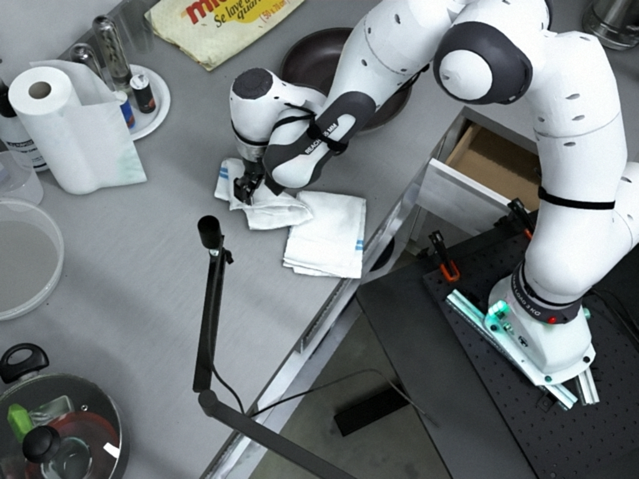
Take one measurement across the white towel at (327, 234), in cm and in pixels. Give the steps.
True size ≈ 16.0 cm
Edges: (288, 231), (363, 237)
Apparent size = √((363 - 288)² + (237 - 231)²) = 75 px
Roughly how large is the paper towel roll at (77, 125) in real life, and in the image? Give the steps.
True size ≈ 29.9 cm
Edges: (39, 61), (114, 185)
Apparent size = √((114 - 39)² + (185 - 61)²) = 145 px
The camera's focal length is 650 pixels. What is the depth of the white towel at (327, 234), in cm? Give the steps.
Distance = focal length × true size / apparent size = 650 × 16.0 / 75 = 138.7 cm
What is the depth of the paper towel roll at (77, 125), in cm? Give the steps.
Distance = focal length × true size / apparent size = 650 × 29.9 / 145 = 134.0 cm
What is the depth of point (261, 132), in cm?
114.4
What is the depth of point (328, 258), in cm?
136.8
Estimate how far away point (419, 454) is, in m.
2.104
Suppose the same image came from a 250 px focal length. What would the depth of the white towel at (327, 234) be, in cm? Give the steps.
Distance = focal length × true size / apparent size = 250 × 16.0 / 75 = 53.3 cm
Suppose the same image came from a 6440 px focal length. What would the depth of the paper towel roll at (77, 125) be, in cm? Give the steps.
Distance = focal length × true size / apparent size = 6440 × 29.9 / 145 = 1328.0 cm
